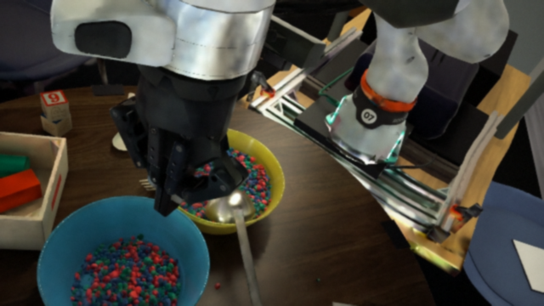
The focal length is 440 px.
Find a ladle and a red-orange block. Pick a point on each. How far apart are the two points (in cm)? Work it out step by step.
Ladle: pixel (227, 206), depth ≈ 55.2 cm
Red-orange block: pixel (9, 189), depth ≈ 53.7 cm
Gap in the image plane ≈ 26.3 cm
Depth gap = 55.2 − 53.7 = 1.5 cm
Distance = √(gap in the image plane² + depth gap²) = √(26.3² + 1.5²) = 26.3 cm
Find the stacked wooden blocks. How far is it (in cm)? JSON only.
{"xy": [56, 129], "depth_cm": 63.9}
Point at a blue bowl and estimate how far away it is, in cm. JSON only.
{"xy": [80, 239], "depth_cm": 51.2}
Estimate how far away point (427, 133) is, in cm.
109.2
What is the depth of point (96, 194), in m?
0.60
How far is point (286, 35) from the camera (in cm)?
33.7
